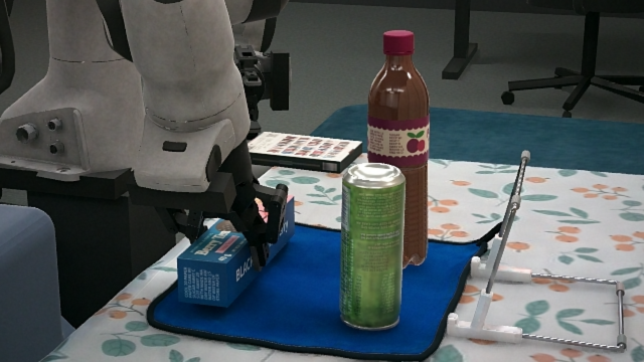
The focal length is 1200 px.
In this image, the depth of the green can at x=380, y=299 is roughly 3.6ft.
As for the wire rack at x=454, y=328 and the flat box at x=322, y=157, the farther away is the flat box.
The distance between the lens and pixel x=397, y=152 is 3.9ft.
